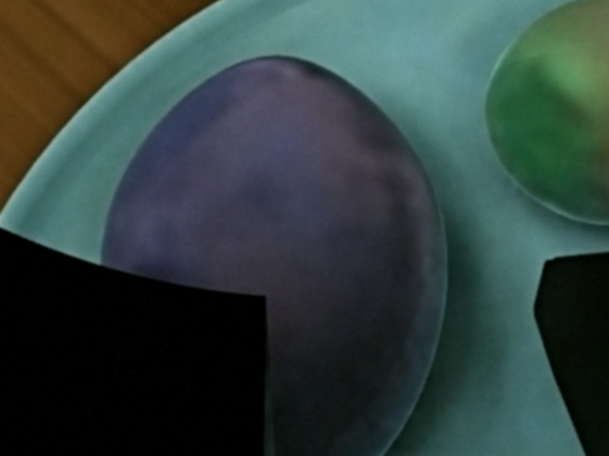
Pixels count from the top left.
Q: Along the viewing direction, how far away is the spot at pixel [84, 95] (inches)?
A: Around 8.1 inches
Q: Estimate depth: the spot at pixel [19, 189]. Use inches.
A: Around 6.7 inches
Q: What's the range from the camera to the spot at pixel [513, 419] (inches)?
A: Around 6.3 inches
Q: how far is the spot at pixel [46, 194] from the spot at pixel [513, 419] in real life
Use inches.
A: Around 4.5 inches
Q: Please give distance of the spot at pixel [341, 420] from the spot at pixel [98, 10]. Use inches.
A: Around 5.7 inches
